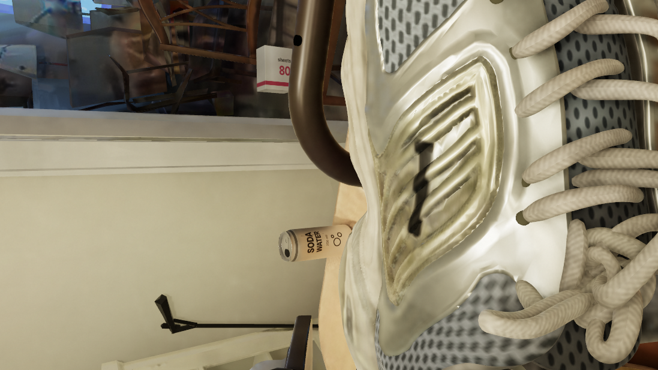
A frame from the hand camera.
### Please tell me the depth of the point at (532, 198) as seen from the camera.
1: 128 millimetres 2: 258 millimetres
1: 128 millimetres

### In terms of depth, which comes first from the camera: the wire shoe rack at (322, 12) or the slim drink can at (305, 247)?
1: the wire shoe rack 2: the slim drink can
1: the wire shoe rack

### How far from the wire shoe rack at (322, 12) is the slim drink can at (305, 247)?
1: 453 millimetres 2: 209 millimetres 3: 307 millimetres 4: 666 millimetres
4: 666 millimetres

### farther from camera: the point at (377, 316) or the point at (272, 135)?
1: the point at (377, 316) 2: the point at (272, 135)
2: the point at (272, 135)

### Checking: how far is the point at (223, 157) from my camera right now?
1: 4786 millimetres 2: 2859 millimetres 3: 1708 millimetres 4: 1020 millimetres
3: 1708 millimetres

